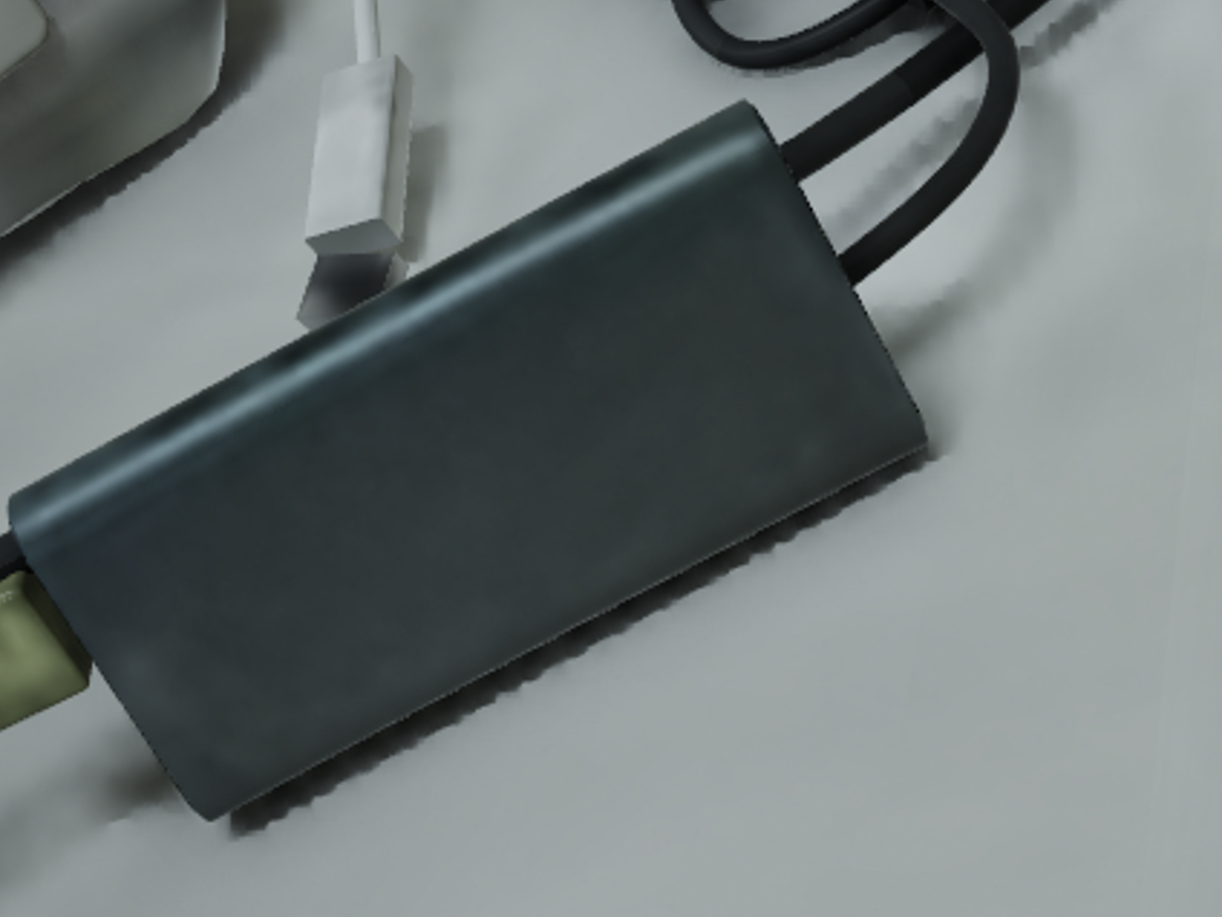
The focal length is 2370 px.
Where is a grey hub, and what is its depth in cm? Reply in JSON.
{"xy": [693, 333], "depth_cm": 29.3}
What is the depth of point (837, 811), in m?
0.271
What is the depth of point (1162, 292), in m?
0.314
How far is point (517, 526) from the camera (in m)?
0.295
